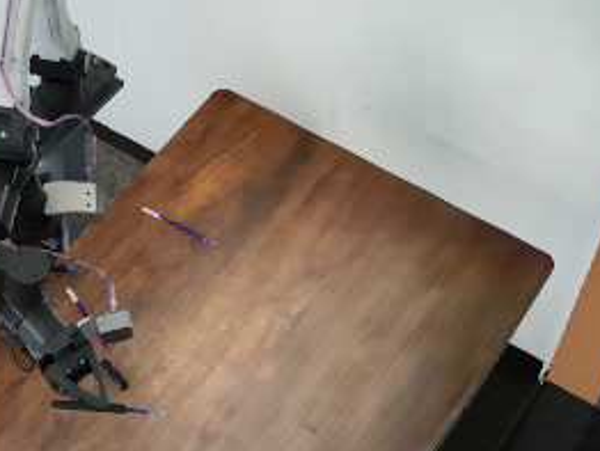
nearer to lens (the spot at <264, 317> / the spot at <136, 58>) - The spot at <264, 317>.
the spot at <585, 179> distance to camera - 254cm.
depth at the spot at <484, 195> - 271cm.
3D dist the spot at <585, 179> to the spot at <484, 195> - 23cm.
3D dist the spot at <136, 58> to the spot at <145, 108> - 14cm.
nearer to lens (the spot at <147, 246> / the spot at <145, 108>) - The spot at <147, 246>.
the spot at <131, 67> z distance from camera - 303cm.
